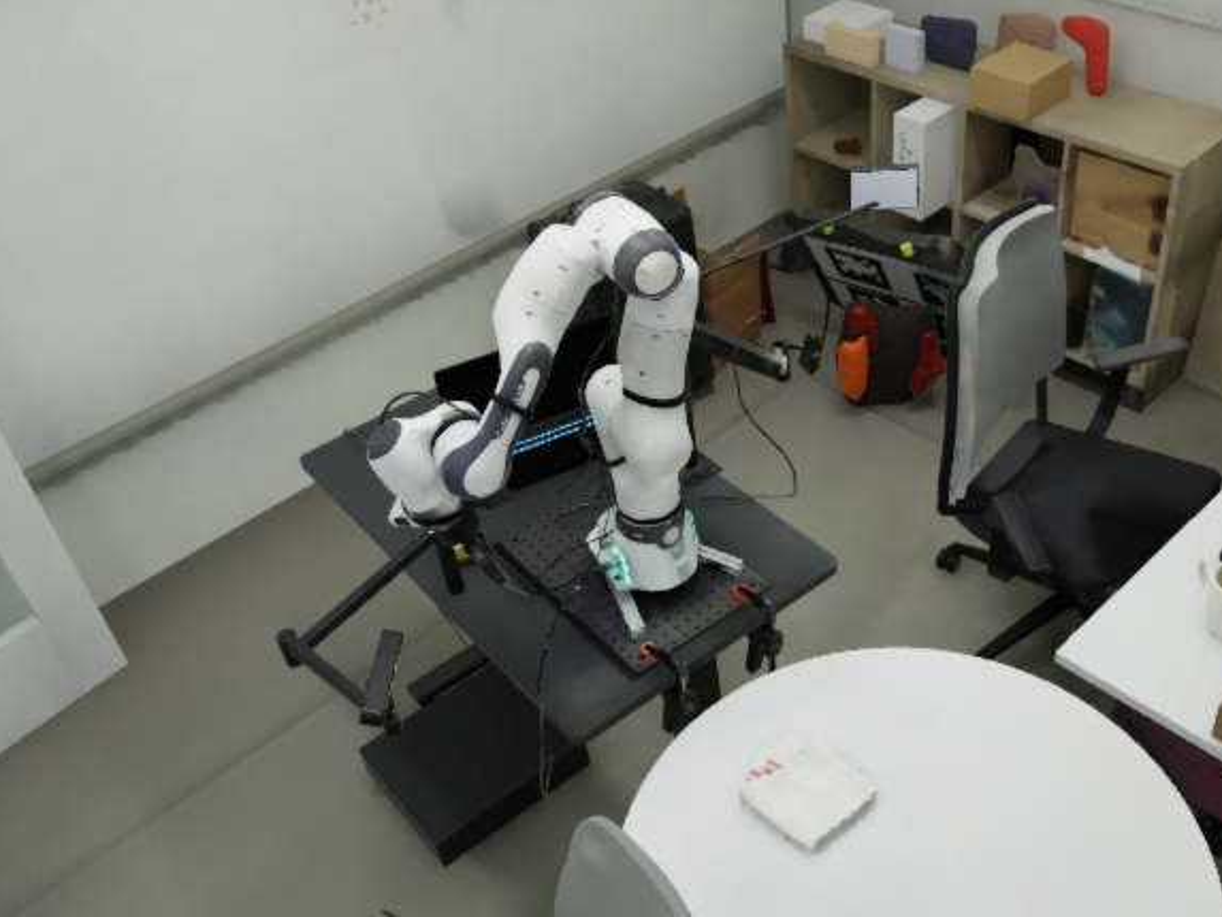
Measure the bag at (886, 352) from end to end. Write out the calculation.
Physical size: about 30.8 cm
Edges: (835, 352), (940, 352)
Size in pixels = 940 - 835 = 105 px
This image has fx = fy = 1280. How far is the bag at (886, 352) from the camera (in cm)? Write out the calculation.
Depth = focal length * physical size / size in pixels = 1280 * 30.8 / 105 = 375.5 cm
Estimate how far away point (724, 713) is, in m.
2.204
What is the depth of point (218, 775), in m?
3.115
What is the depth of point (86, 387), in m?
3.287
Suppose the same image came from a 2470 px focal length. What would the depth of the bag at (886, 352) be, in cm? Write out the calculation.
Depth = focal length * physical size / size in pixels = 2470 * 30.8 / 105 = 724.5 cm
